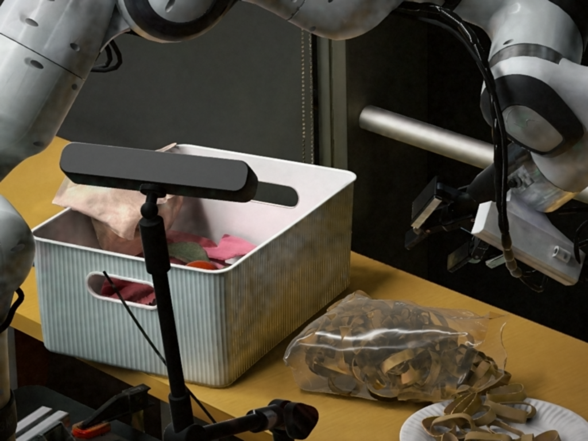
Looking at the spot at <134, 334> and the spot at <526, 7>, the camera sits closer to the spot at <526, 7>.
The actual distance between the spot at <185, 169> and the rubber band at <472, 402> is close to 83 centimetres.
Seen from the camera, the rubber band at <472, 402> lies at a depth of 276 centimetres.
